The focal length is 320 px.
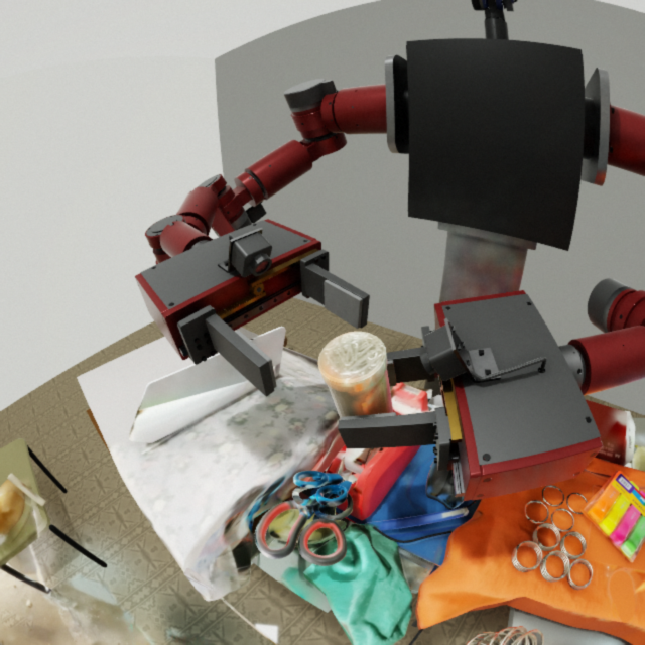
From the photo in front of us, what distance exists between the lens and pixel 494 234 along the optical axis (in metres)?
0.442

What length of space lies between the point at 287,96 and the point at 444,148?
362 mm

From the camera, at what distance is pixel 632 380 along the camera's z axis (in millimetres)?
154

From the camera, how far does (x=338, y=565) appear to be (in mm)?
265

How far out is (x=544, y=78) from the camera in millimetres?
273

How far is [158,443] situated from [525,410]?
39.2cm

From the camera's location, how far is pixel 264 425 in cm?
35.9

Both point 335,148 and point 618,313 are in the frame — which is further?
point 335,148

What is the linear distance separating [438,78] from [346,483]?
57.3 centimetres

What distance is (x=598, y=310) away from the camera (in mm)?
236

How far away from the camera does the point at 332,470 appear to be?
338 millimetres

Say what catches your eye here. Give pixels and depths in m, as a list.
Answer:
- slender blue cylinder (389, 525): 0.322 m

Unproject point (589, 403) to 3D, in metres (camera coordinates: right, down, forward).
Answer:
(0.836, 0.254, 0.722)

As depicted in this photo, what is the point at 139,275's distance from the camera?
24.1 centimetres

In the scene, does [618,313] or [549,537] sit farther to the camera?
[549,537]

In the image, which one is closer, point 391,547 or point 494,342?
point 494,342

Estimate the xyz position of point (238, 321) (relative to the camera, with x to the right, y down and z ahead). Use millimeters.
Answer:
(-66, 0, 243)

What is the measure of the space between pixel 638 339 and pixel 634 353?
0.044 ft
